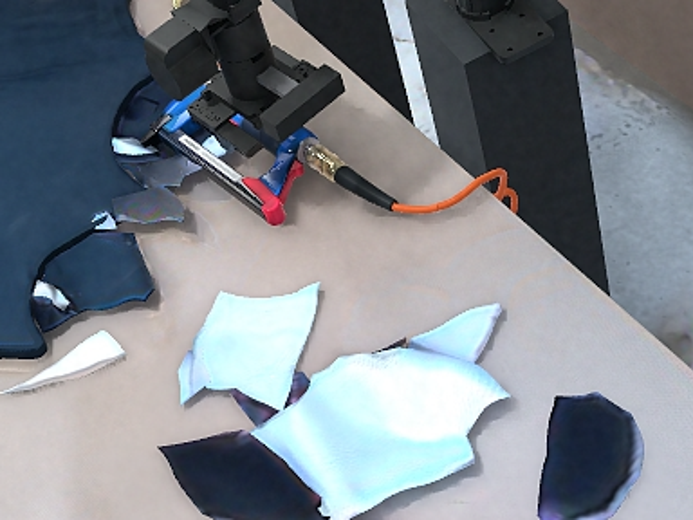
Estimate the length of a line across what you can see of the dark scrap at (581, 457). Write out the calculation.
Actual span ≈ 8.9 cm
Edges: (547, 452), (642, 466)
Span in the image = √((642 - 547)² + (466 - 452)²) = 96 px
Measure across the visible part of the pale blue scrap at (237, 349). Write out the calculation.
Actual span ≈ 11.0 cm
Edges: (193, 345), (299, 355)
Span in the image = √((299 - 193)² + (355 - 345)²) = 106 px
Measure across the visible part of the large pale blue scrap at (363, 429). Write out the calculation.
Actual span ≈ 30.1 cm
Edges: (194, 504), (489, 374)
Span in the image = √((489 - 194)² + (504 - 374)²) = 322 px
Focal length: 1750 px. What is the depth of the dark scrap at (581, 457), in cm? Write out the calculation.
Distance = focal length × actual span / span in the image = 1750 × 8.9 / 96 = 162.2 cm
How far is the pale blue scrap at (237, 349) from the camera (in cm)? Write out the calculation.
Distance = focal length × actual span / span in the image = 1750 × 11.0 / 106 = 181.6 cm
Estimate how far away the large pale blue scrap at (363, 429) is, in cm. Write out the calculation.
Distance = focal length × actual span / span in the image = 1750 × 30.1 / 322 = 163.6 cm
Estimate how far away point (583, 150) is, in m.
2.180
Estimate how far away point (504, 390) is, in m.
1.650
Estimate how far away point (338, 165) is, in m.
1.863
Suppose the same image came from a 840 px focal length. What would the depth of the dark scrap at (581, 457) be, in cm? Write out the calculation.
Distance = focal length × actual span / span in the image = 840 × 8.9 / 96 = 77.9 cm
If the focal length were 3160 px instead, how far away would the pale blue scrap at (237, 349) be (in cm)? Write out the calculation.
Distance = focal length × actual span / span in the image = 3160 × 11.0 / 106 = 327.9 cm
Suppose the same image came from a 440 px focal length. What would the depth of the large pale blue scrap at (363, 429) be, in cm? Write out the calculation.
Distance = focal length × actual span / span in the image = 440 × 30.1 / 322 = 41.1 cm
